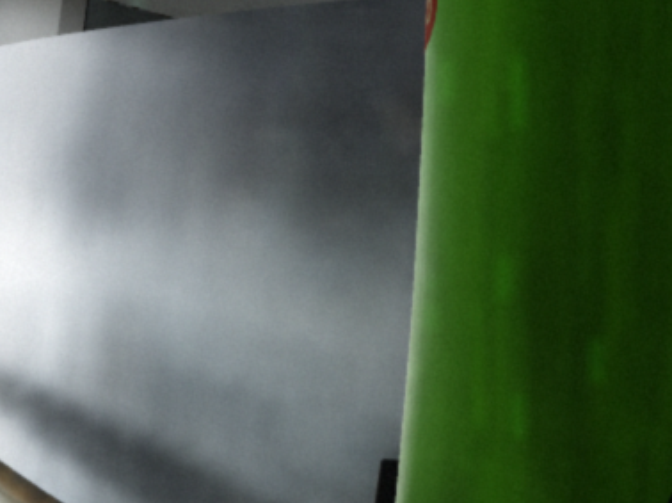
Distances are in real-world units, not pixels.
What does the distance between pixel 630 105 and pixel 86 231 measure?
1.132ft

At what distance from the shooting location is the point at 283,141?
0.329 m

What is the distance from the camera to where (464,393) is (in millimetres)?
121

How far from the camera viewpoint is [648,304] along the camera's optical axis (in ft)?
0.354

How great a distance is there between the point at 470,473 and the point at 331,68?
0.209 m

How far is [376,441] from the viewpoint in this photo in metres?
0.282

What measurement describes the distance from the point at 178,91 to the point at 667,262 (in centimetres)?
29.3

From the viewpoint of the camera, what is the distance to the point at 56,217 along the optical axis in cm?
46.0

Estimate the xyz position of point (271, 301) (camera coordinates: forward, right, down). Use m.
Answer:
(0.325, -0.019, 0.014)

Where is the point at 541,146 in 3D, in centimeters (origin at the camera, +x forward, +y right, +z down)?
(11.7, 2.2, -1.1)

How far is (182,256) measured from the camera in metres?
0.369

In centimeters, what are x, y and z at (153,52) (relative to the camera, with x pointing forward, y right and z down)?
(40.1, -6.4, -7.0)

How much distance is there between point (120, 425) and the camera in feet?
1.285

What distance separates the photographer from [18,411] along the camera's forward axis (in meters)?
0.472

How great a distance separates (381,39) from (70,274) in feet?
0.639

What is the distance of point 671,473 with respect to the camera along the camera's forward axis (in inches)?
4.15
